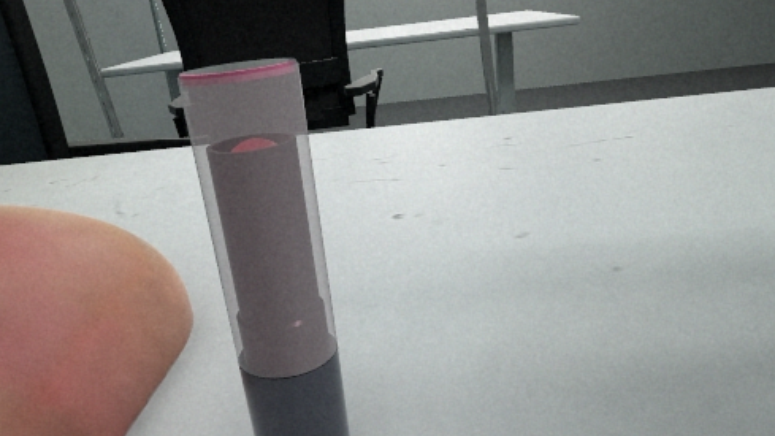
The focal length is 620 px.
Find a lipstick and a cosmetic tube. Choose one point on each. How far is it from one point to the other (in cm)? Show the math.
Lipstick: at (295, 405), depth ≈ 11.3 cm
Cosmetic tube: at (268, 168), depth ≈ 9.6 cm
Offset across the image ≈ 4.0 cm
Depth offset = 11.3 - 9.6 = 1.7 cm
Straight-line distance = √(offset across the image² + depth offset²) = √(4.0² + 1.7²) = 4.3 cm
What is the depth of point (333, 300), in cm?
21.9
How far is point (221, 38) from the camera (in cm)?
152.1
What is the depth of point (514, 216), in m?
0.28
